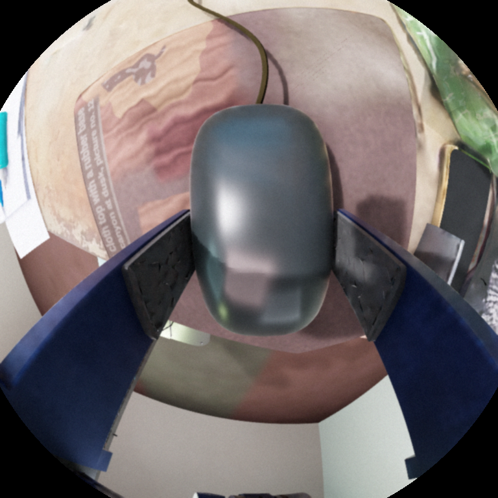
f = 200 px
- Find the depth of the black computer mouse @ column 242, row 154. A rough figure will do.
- The black computer mouse @ column 242, row 154 sits 6 centimetres from the camera.
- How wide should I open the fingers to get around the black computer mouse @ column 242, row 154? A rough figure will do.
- The width of the black computer mouse @ column 242, row 154 is 5 centimetres.
